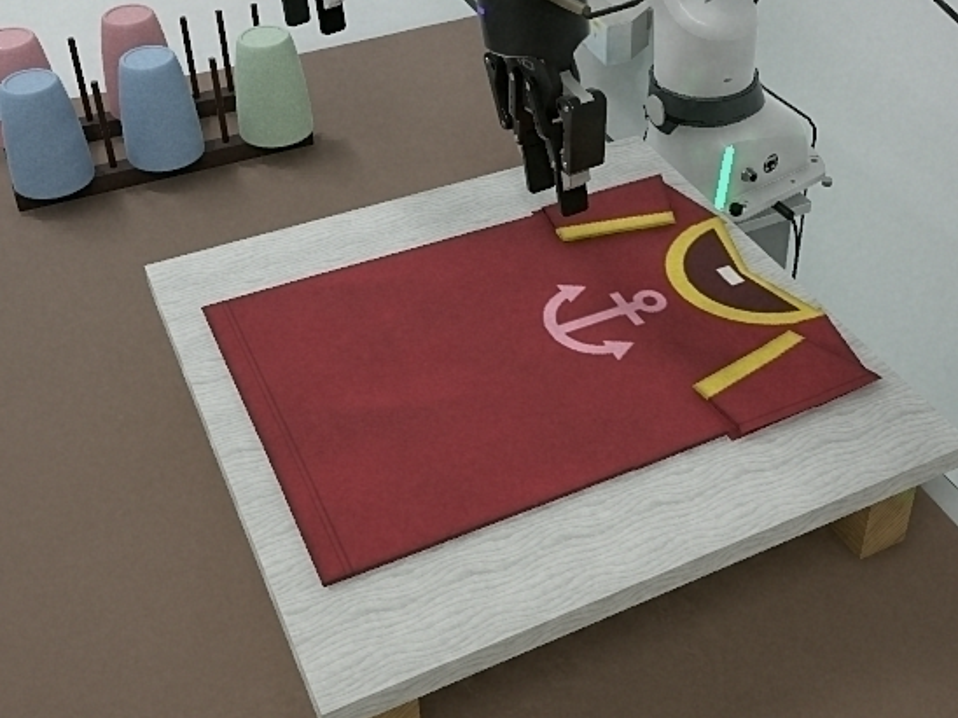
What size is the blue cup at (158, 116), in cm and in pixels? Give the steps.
True size: about 12.7 cm
Opposite edges: (144, 45), (169, 170)
Size in the image = sqrt((169 - 144)^2 + (170 - 45)^2) = 127 px
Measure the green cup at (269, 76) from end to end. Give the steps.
True size: about 12.6 cm
Opposite edges: (263, 24), (278, 146)
Size in the image = sqrt((278 - 263)^2 + (146 - 24)^2) = 123 px
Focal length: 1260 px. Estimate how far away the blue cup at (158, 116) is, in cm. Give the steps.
Depth = focal length * true size / size in the image = 1260 * 12.7 / 127 = 126.0 cm
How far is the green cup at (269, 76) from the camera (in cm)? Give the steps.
Depth = focal length * true size / size in the image = 1260 * 12.6 / 123 = 129.1 cm
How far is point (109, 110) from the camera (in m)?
1.418
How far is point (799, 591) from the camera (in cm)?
87.3
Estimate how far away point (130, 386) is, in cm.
104.2
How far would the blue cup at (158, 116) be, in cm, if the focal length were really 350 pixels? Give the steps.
Depth = focal length * true size / size in the image = 350 * 12.7 / 127 = 35.0 cm
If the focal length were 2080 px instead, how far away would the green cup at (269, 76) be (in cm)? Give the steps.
Depth = focal length * true size / size in the image = 2080 * 12.6 / 123 = 213.1 cm
